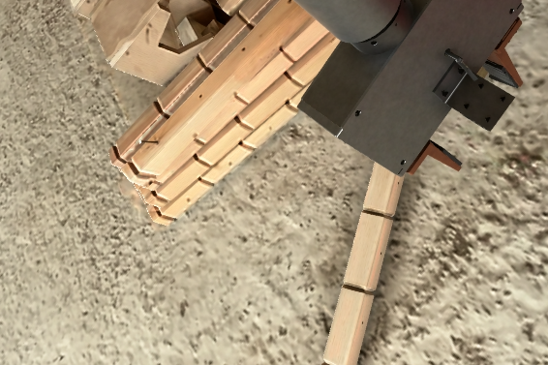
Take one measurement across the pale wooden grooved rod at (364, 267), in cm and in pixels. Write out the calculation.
True size ≈ 3.3 cm
Edges: (347, 263), (380, 271)
Apparent size = √((380 − 347)² + (271 − 263)²) = 34 px
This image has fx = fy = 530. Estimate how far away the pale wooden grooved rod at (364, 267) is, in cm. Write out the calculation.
Depth = focal length × true size / apparent size = 530 × 3.3 / 34 = 51.4 cm
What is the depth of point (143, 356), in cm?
63.5
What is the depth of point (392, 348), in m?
0.496
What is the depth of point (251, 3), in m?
0.581
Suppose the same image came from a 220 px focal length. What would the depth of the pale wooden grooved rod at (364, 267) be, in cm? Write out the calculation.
Depth = focal length × true size / apparent size = 220 × 3.3 / 34 = 21.4 cm
